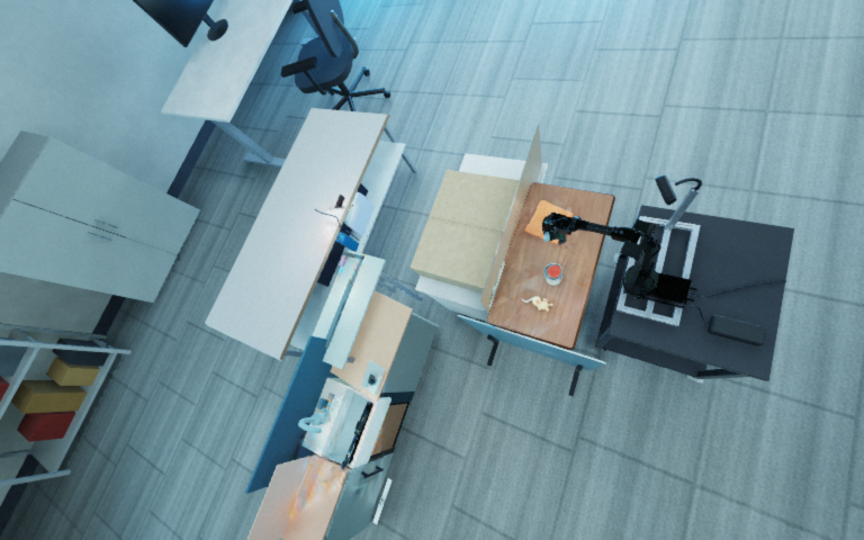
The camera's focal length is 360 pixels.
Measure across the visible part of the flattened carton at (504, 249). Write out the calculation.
Physical size ≈ 74.5 cm
Edge pixels: (485, 309), (540, 144)
Size in pixels = sqrt((540 - 485)^2 + (309 - 144)^2) = 174 px
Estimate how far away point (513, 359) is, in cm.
201.5
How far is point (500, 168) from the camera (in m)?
1.74
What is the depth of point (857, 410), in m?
1.51
